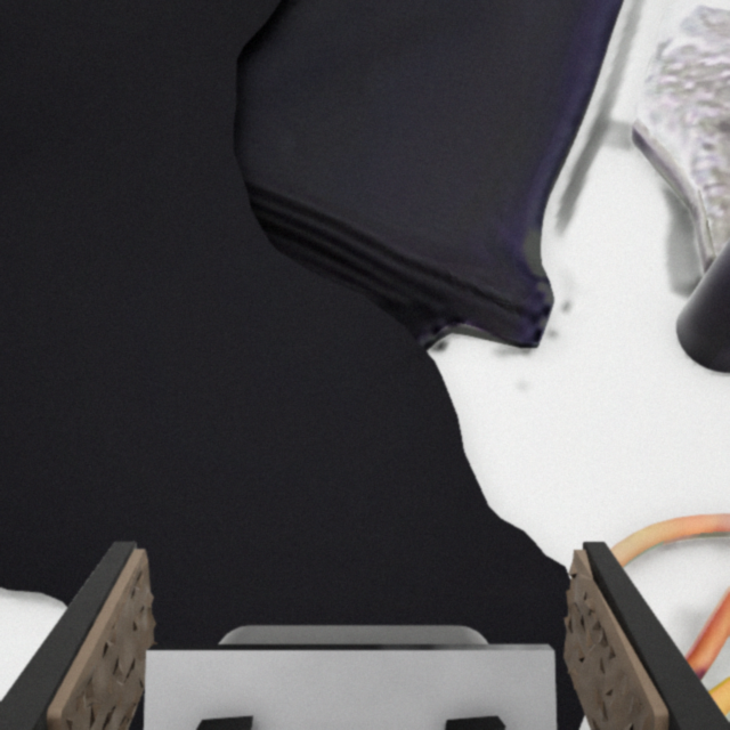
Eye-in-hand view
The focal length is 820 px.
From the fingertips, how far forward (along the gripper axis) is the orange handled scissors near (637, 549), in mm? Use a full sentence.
The axial distance from the jaws to the orange handled scissors near (637, 549) is 142mm.

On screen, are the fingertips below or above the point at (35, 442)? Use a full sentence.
The fingertips appear below the point at (35, 442) in the photo.

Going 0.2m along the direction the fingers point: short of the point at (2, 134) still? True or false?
true

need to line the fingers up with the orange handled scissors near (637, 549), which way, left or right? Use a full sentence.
To reach the orange handled scissors near (637, 549), the hand has to go right.

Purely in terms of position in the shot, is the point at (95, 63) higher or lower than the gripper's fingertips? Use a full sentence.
The point at (95, 63) is higher in the shot.

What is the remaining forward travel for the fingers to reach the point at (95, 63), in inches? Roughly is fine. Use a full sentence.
The gripper's remaining advance to be level with the point at (95, 63) is 12in.

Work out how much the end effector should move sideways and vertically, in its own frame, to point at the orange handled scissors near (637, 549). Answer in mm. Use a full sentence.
To line the gripper up with the orange handled scissors near (637, 549) in its own frame, it should move 105mm right and 68mm down.

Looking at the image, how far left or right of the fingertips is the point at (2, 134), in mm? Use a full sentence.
The lateral move that lines the hand up with the point at (2, 134) is 176mm left.

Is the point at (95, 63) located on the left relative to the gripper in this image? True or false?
true

